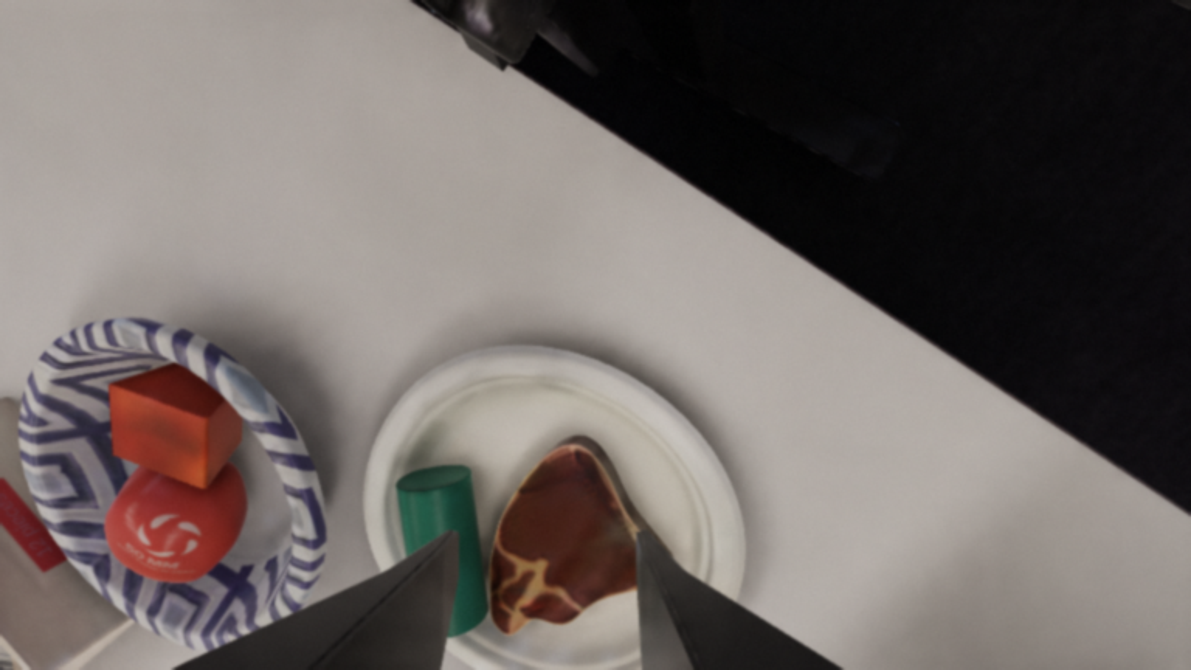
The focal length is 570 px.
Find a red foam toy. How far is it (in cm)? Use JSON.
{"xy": [176, 537], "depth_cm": 23.2}
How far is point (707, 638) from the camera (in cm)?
8.0
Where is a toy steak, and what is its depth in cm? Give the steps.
Pixel: (590, 518)
Opposite edges: (517, 488), (593, 604)
Span in the image = sqrt((593 - 517)**2 + (604 - 488)**2) = 139 px
True span ~ 5.5 cm
Depth = focal length * true span / span in the image = 570 * 5.5 / 139 = 22.6 cm
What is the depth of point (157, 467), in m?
0.233
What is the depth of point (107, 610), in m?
0.273
